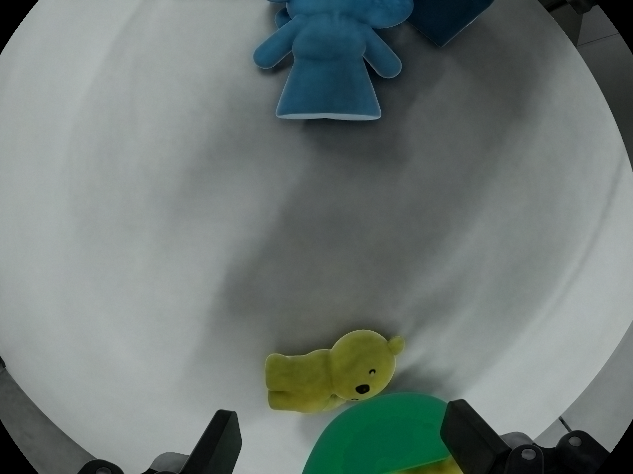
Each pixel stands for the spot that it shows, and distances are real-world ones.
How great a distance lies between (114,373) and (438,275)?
0.31m

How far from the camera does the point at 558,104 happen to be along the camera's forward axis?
4.28 inches

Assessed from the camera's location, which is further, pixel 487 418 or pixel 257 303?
pixel 487 418

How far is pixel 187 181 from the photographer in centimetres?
12.8

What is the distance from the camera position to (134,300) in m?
0.15

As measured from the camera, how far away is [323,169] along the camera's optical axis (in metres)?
0.13

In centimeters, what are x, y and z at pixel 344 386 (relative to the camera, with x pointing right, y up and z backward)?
(1.6, -8.2, -12.2)

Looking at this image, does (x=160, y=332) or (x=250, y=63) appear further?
(x=160, y=332)

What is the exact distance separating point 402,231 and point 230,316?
118 mm

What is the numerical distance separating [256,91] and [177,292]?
0.13m

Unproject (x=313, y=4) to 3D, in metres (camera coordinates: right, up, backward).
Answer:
(-0.001, 0.097, -0.074)

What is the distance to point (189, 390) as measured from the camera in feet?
0.57

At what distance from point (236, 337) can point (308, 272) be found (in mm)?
71

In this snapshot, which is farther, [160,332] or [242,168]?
[160,332]

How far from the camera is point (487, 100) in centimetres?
11.4

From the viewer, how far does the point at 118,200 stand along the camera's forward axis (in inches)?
5.14

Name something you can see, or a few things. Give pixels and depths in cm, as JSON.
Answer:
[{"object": "yellow toy", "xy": [314, 377], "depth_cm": 12.8}, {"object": "blue toy", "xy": [349, 89], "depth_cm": 8.9}]

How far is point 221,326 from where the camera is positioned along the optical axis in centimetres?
15.3
